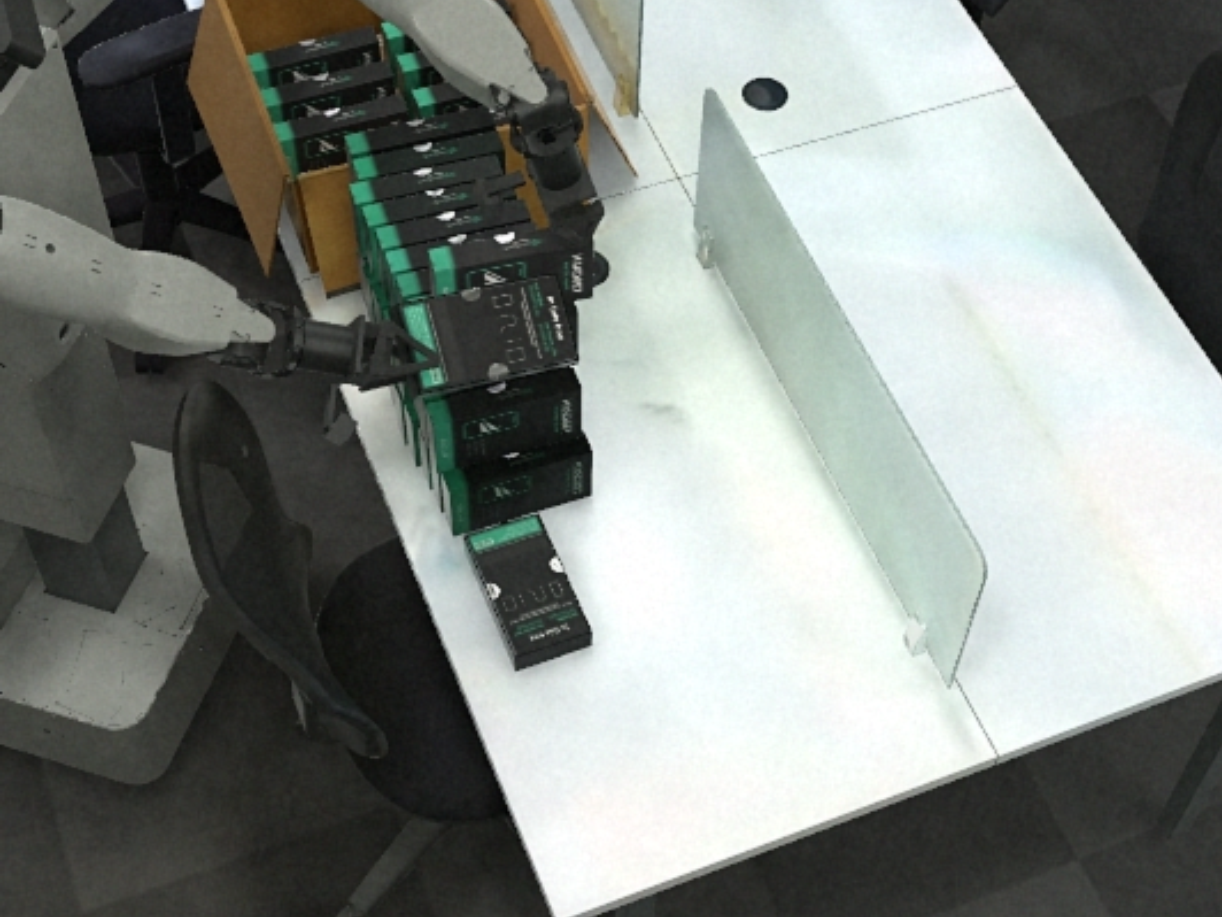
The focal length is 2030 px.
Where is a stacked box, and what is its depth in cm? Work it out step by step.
Position in the image: (499, 497)
Opposite edges: (443, 505), (592, 461)
Size in pixels = sqrt((592 - 443)**2 + (505 - 461)**2) = 155 px
True size ~ 20.6 cm
Depth = focal length * true size / size in pixels = 2030 * 20.6 / 155 = 269.8 cm
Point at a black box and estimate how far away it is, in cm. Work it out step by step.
Position in the image: (513, 322)
Opposite edges: (427, 346), (567, 316)
Size in pixels = sqrt((567 - 427)**2 + (346 - 316)**2) = 143 px
True size ~ 17.1 cm
Depth = focal length * true size / size in pixels = 2030 * 17.1 / 143 = 242.7 cm
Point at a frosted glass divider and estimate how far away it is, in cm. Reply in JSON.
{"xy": [749, 265], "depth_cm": 289.3}
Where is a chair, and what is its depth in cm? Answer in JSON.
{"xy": [373, 605], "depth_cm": 296.2}
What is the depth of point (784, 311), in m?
2.81
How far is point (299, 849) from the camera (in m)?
3.25
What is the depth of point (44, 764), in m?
3.30
